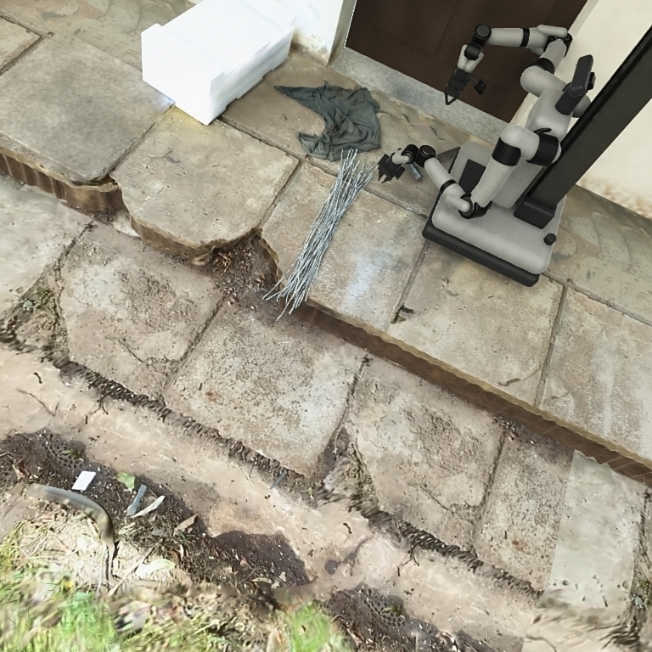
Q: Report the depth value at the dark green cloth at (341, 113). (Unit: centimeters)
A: The dark green cloth at (341, 113) lies at roughly 249 cm from the camera.
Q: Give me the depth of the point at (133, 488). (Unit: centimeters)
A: Seen from the camera, the point at (133, 488) lies at a depth of 187 cm.
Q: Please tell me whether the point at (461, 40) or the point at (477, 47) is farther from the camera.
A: Between the point at (461, 40) and the point at (477, 47), the more distant from the lens is the point at (461, 40).
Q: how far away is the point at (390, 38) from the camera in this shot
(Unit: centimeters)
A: Relative to the camera, the point at (390, 38) sits at a depth of 264 cm.
